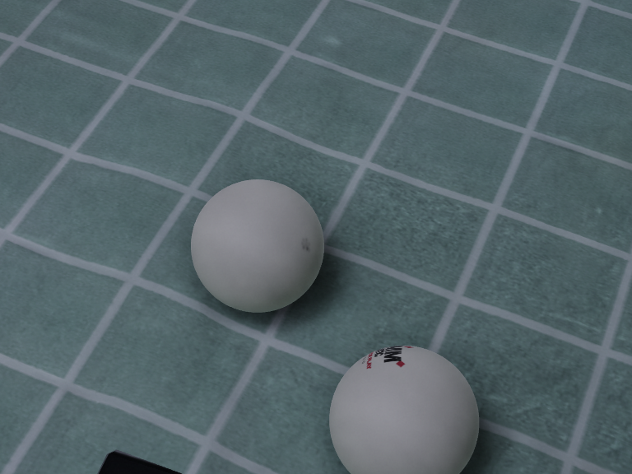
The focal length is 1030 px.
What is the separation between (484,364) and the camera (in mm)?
311

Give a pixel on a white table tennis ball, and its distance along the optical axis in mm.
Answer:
(371, 407), 260 mm

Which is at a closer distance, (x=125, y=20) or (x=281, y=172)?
(x=281, y=172)

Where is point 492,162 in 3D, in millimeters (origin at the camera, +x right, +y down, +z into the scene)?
(62, -26, 362)

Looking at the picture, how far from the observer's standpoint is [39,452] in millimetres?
288

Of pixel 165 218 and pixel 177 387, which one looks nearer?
pixel 177 387

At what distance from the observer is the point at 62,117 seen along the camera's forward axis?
0.37 metres

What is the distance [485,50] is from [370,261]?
0.11 meters

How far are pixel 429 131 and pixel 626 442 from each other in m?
0.13

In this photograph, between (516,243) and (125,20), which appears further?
(125,20)

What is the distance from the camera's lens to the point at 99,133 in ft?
1.19

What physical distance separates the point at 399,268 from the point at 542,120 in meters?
0.09

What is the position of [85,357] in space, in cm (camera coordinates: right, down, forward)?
(-6.9, 3.6, 30.6)

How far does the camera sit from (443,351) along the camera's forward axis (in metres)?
0.32

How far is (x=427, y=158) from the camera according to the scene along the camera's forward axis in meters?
0.36

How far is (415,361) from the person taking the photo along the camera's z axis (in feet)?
0.87

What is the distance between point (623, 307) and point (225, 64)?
0.551 feet

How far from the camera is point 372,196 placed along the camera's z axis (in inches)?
13.79
